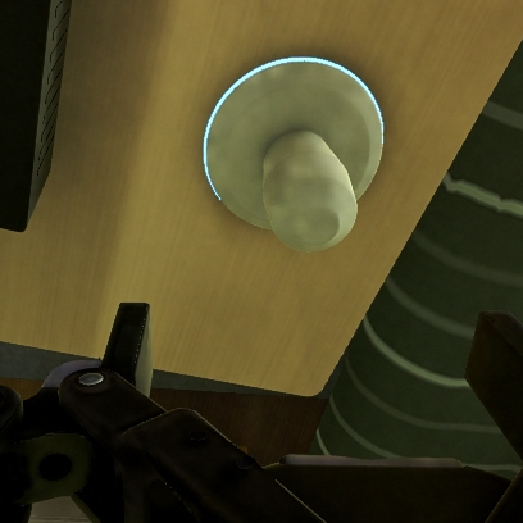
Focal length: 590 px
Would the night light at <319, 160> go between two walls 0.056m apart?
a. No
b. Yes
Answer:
a.
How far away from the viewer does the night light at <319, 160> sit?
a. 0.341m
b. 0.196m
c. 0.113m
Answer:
a.
